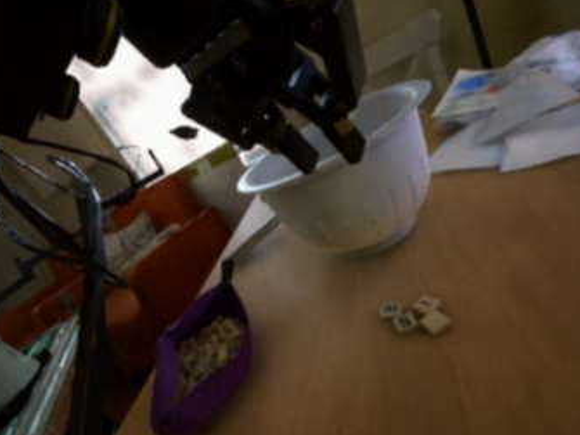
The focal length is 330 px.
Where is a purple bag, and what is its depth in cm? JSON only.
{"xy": [177, 420], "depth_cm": 30.5}
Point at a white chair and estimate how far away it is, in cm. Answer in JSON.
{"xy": [418, 28], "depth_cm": 111.0}
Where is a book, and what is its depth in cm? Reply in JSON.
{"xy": [471, 89], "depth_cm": 65.2}
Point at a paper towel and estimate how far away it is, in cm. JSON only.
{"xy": [560, 134], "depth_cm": 42.9}
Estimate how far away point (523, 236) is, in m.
0.325
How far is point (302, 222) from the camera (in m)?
0.392
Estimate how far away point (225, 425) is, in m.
0.322
